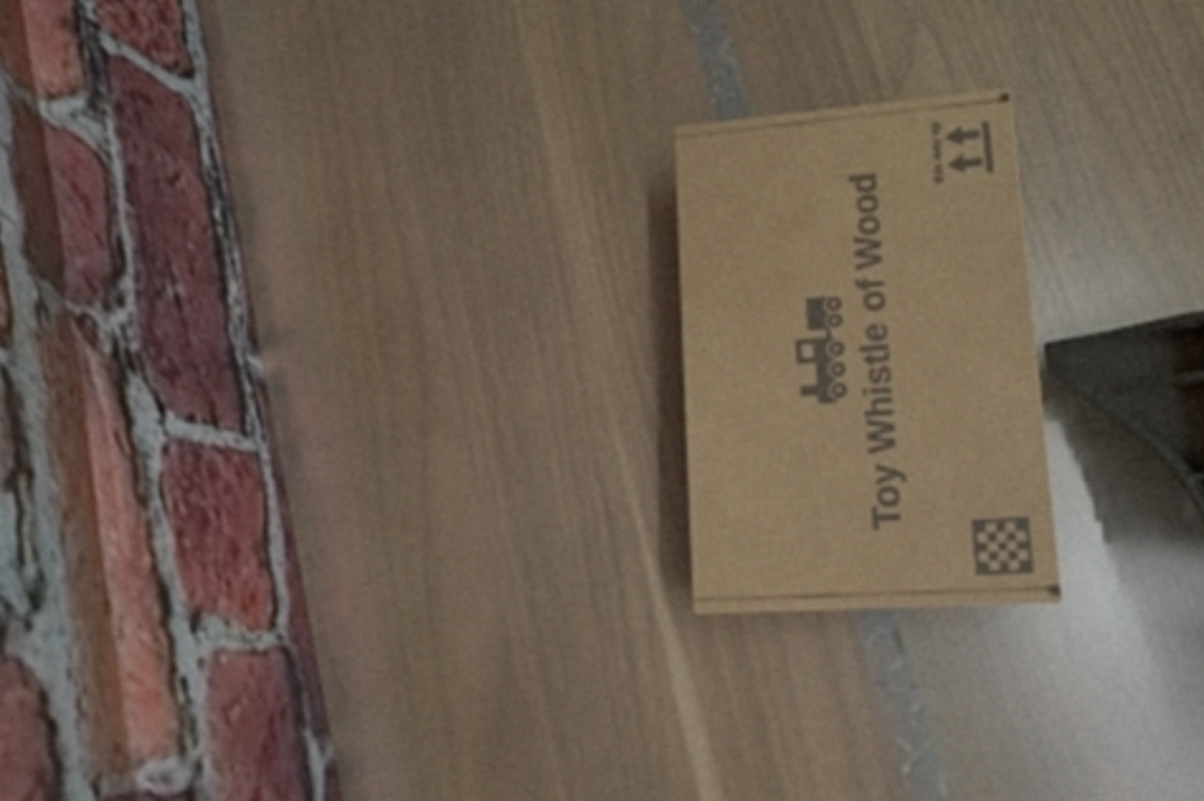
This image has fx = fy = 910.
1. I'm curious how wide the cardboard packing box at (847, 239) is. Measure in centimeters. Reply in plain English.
Roughly 14.3cm.
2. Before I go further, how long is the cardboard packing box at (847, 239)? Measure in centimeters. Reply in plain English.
Around 20.9cm, longest side.
